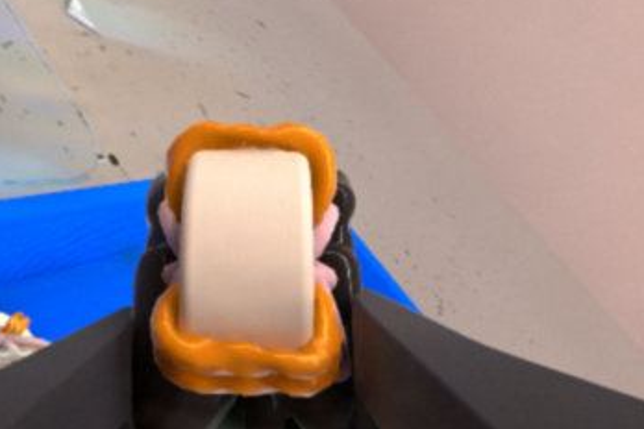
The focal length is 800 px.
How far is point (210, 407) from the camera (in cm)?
8.6
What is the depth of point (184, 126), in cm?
47.2
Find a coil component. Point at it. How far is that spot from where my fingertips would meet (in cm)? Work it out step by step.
Where the fingertips would meet: at (245, 345), depth ≈ 9.9 cm
Coil component: at (254, 379), depth ≈ 7.4 cm
Ahead = object depth − fingertip depth = 7.4 − 9.9 = -2.5 cm
Right of the fingertips ≈ 0.1 cm
Down from the fingertips ≈ -0.3 cm
Total distance = √(ahead² + right² + down²) = √((-2.5)² + 0.1² + (-0.3)²) = 2.5 cm
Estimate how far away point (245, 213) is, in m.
0.07
